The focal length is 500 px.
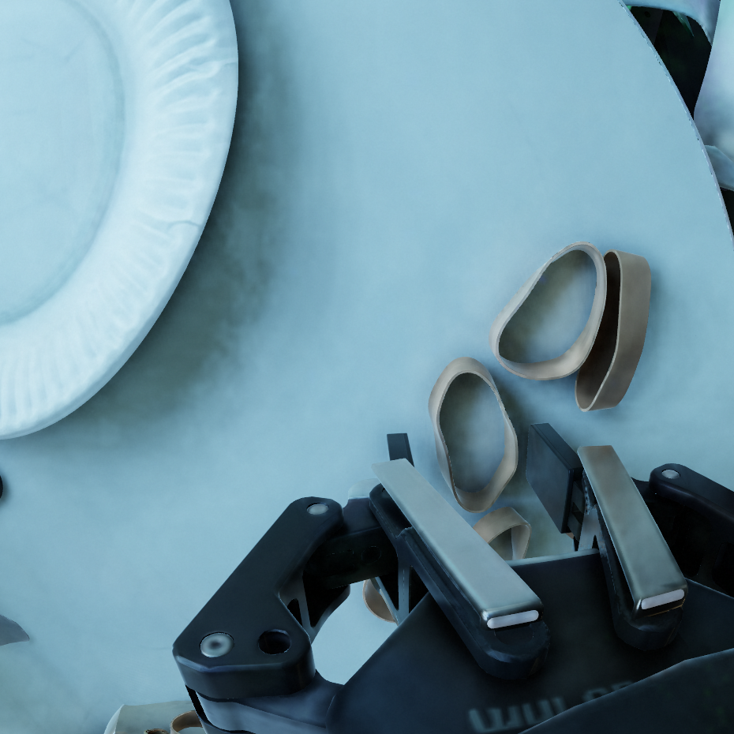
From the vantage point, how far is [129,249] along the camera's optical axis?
0.475ft

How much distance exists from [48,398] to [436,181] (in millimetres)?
148

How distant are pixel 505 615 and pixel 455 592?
0.039ft

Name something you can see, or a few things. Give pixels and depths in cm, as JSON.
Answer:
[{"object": "rubber band", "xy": [511, 451], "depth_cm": 16.8}]

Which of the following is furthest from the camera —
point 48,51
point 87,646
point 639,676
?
point 87,646

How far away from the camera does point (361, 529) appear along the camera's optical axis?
116 mm

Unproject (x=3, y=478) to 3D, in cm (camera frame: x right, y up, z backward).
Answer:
(-16.3, -5.0, -18.1)

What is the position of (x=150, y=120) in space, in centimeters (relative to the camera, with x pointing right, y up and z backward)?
(-7.0, 8.1, -14.0)

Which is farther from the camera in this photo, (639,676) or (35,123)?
(35,123)

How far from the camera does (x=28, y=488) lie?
0.598 ft

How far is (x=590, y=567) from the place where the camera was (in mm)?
89

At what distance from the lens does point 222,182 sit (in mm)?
152

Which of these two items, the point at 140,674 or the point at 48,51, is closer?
the point at 48,51

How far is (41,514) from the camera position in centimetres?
18.6

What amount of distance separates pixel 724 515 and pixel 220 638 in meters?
0.112

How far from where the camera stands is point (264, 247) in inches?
6.21

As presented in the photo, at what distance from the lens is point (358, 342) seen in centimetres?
16.6

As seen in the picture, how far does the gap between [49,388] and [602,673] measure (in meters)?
0.173
